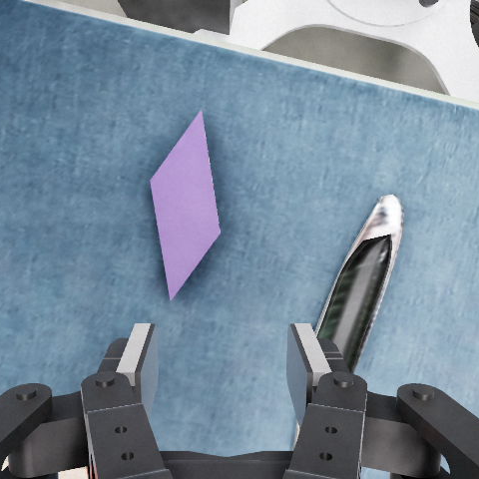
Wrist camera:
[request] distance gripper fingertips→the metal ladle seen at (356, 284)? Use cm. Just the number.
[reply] 7.3
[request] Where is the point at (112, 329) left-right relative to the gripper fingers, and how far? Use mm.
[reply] 46 left
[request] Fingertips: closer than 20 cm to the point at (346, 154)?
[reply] Yes
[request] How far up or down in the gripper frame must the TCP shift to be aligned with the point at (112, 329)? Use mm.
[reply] 14 down
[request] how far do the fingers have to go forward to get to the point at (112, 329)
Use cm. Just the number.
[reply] 5.4
